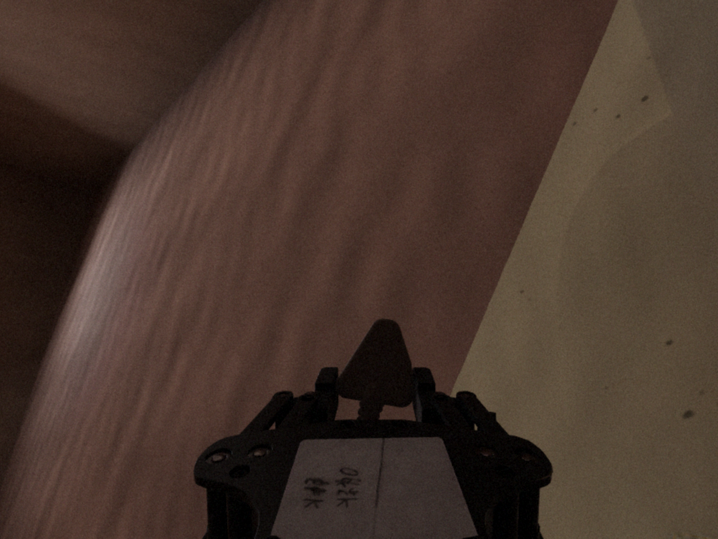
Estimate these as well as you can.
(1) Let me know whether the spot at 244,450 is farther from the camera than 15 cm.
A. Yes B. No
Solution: B
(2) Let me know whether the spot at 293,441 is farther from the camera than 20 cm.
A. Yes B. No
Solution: B
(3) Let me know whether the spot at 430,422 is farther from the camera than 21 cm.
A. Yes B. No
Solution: B
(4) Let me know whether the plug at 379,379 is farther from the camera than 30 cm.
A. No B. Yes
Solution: A
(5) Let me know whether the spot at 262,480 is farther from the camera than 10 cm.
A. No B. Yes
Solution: A
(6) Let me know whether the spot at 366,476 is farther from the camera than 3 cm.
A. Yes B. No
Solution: A
